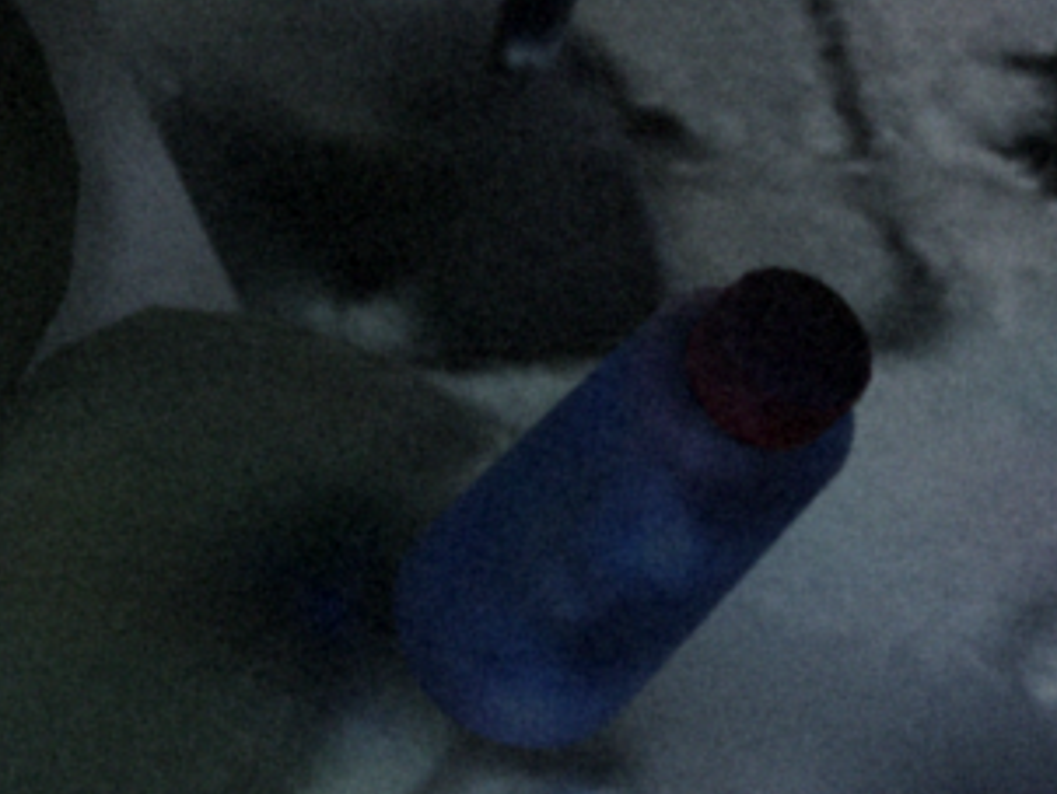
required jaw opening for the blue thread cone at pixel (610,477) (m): 0.041
